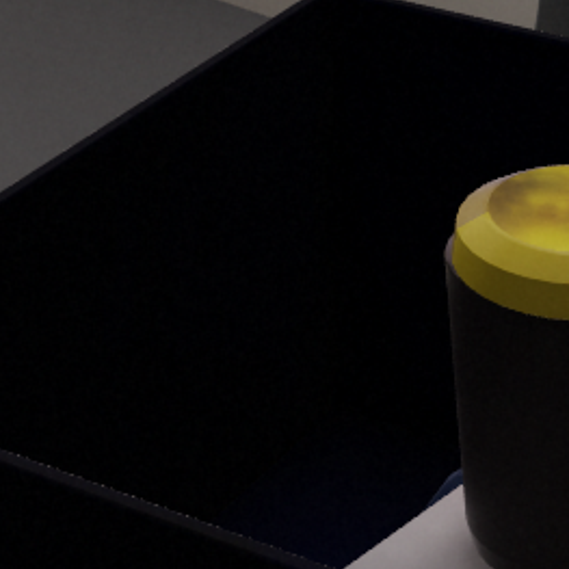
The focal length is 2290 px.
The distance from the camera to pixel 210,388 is 1.65 meters.
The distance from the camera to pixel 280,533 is 1.69 meters.
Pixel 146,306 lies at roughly 1.55 meters from the camera.
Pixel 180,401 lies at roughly 1.62 meters from the camera.
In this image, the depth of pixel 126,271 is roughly 1.52 meters.
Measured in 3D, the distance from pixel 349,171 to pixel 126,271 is 0.26 meters.
